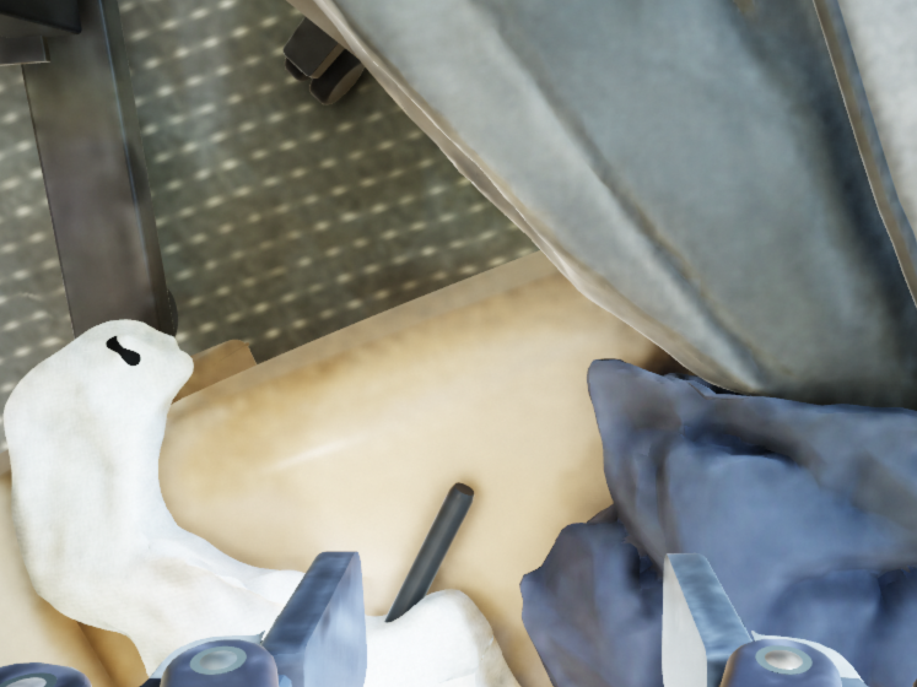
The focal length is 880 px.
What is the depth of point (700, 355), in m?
0.288
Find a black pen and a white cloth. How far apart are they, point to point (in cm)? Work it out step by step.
Black pen: pixel (405, 601), depth ≈ 37.3 cm
White cloth: pixel (97, 463), depth ≈ 38.1 cm
Offset in the image plane ≈ 14.6 cm
Depth offset = 38.1 − 37.3 = 0.8 cm
Straight-line distance = √(offset in the image plane² + depth offset²) = √(14.6² + 0.8²) = 14.6 cm
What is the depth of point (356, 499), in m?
0.373
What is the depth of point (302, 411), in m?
0.375
